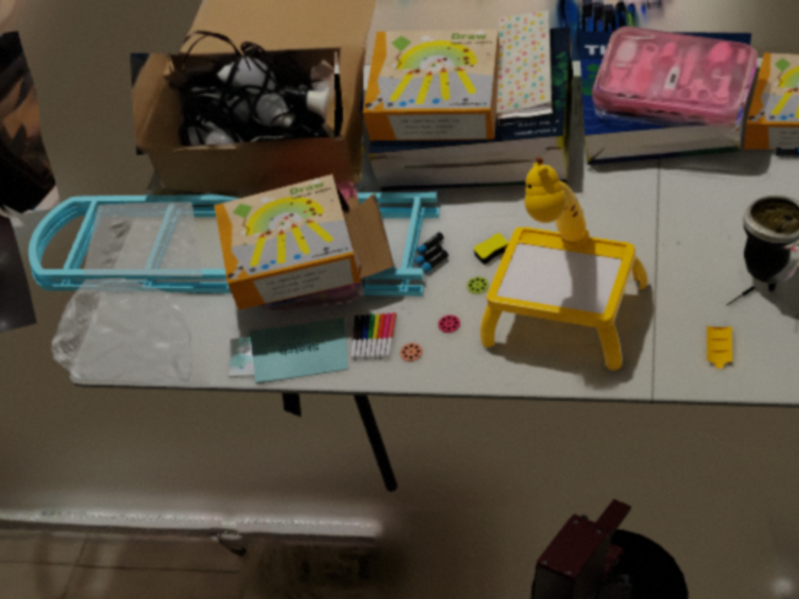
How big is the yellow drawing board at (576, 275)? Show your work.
Physical size ≈ 18.8 cm
Endpoints: (500, 262), (626, 284)
Apparent size = √((626 − 500)² + (284 − 262)²) = 128 px
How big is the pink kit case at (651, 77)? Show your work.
Physical size ≈ 24.5 cm
Endpoints: (599, 70), (749, 92)
Apparent size = √((749 − 599)² + (92 − 70)²) = 152 px
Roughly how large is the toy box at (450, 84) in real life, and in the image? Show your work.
Physical size ≈ 20.9 cm
Endpoints: (368, 84), (497, 84)
Apparent size = 497 − 368 = 129 px
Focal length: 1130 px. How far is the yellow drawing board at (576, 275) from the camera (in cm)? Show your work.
Depth = focal length × physical size / apparent size = 1130 × 18.8 / 128 = 166.0 cm
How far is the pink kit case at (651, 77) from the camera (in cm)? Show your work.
Depth = focal length × physical size / apparent size = 1130 × 24.5 / 152 = 182.1 cm
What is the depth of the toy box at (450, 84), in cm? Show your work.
Depth = focal length × physical size / apparent size = 1130 × 20.9 / 129 = 183.1 cm
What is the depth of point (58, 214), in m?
1.927
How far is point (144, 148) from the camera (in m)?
1.862
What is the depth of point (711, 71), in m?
1.819
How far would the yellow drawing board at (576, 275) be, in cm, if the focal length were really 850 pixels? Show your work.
Depth = focal length × physical size / apparent size = 850 × 18.8 / 128 = 124.8 cm
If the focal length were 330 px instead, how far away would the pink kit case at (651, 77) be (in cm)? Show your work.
Depth = focal length × physical size / apparent size = 330 × 24.5 / 152 = 53.2 cm
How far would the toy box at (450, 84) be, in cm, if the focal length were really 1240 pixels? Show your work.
Depth = focal length × physical size / apparent size = 1240 × 20.9 / 129 = 200.9 cm
